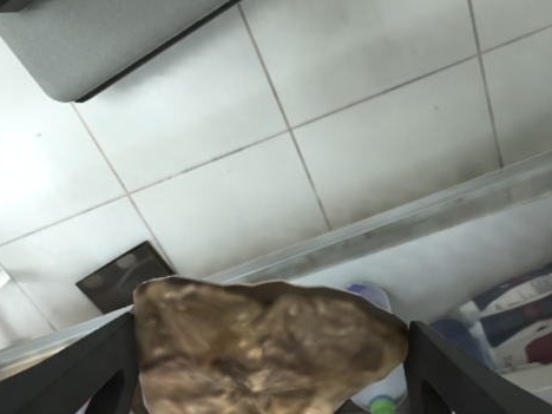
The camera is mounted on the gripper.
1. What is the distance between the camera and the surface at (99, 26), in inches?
30.0in
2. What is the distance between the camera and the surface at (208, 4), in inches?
29.6in
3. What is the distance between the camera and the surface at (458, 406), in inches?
3.2in
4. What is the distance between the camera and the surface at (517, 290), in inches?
26.2in
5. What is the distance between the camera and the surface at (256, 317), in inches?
4.1in
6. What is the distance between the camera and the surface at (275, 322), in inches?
4.1in
